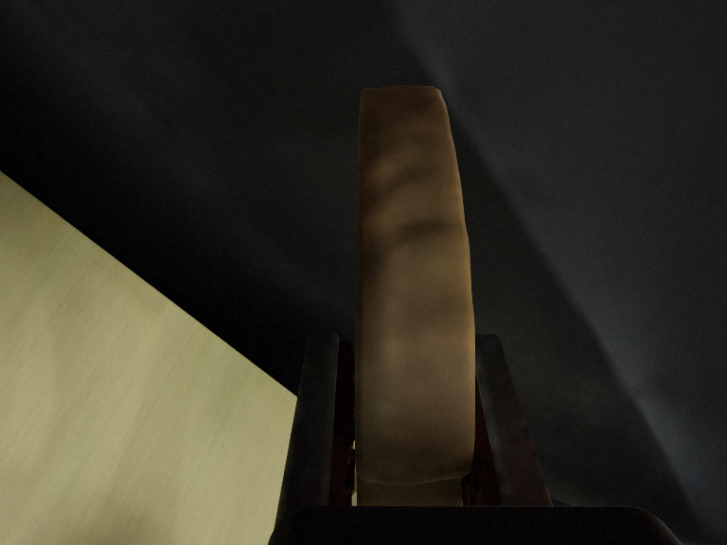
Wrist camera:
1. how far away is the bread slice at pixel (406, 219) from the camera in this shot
9.9 centimetres
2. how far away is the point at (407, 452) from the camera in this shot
9.1 centimetres
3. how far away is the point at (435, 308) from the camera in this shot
9.1 centimetres
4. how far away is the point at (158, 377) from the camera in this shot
38.3 centimetres
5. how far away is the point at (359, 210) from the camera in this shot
10.1 centimetres
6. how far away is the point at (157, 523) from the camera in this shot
38.2 centimetres
